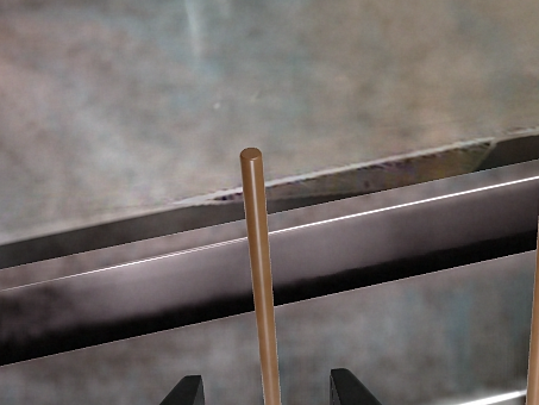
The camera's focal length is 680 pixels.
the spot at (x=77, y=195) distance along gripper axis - 10cm.
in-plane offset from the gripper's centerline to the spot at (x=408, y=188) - 4cm to the right, 1cm up.
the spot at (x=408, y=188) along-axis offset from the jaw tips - 6cm.
